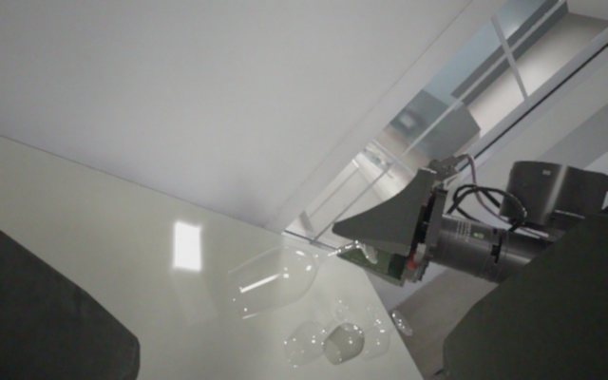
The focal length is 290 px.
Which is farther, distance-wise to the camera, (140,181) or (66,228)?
(140,181)

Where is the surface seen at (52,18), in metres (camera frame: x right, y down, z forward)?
(-0.319, -0.218, 0.363)

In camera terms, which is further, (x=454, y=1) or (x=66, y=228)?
(x=454, y=1)

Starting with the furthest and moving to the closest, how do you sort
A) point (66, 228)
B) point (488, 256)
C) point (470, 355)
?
point (66, 228)
point (488, 256)
point (470, 355)

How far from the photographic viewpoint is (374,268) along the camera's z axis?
33.8cm

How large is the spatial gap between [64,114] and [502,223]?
1.641m

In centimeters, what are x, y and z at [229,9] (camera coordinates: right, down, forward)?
(-10.8, -26.1, 41.3)

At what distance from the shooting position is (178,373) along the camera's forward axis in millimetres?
349

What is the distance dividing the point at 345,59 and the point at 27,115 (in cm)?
50.7

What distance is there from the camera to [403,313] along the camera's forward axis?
1546 millimetres

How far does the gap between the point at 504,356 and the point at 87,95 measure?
0.549m

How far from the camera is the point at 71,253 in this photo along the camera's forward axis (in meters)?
0.366

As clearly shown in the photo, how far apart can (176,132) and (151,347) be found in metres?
0.335

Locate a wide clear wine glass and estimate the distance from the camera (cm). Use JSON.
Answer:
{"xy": [257, 291], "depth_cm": 28.4}

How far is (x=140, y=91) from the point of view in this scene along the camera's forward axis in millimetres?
447

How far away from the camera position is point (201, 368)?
37.2cm

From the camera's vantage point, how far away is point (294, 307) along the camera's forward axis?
1.894 ft

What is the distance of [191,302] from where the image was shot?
0.430m
